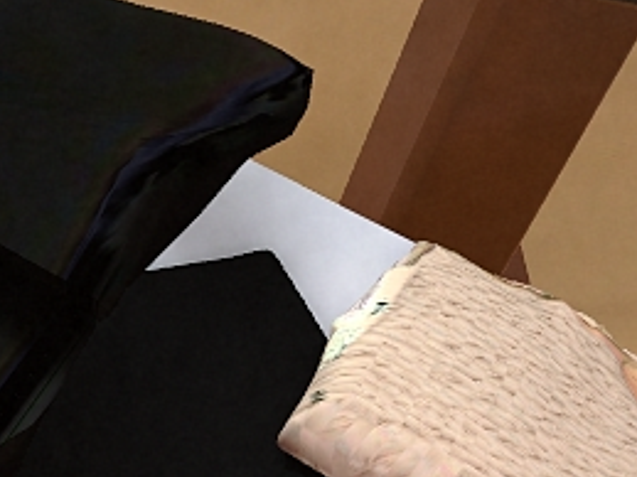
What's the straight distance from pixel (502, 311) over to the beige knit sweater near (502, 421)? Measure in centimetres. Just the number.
9.0
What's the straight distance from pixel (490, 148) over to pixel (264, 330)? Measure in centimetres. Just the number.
29.4
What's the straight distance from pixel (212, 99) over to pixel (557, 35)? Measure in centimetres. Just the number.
66.4
